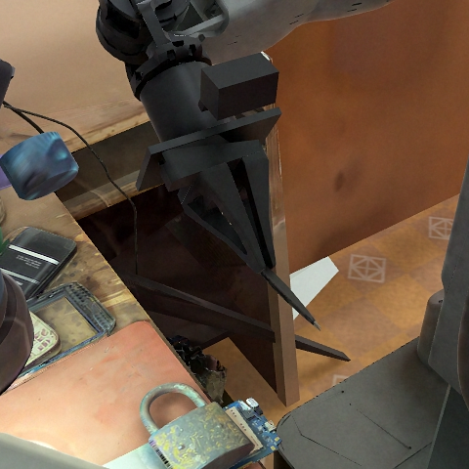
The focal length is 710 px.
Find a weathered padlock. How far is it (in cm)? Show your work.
Location: (221, 448)
Edges: (160, 458), (219, 405)
Size in the image = √((219 − 160)² + (458 − 405)²) = 79 px
True size ≈ 5.0 cm
Depth = focal length × true size / size in the image = 710 × 5.0 / 79 = 44.9 cm
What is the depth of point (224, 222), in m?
0.52
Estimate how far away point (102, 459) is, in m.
0.45
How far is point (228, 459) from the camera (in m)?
0.44
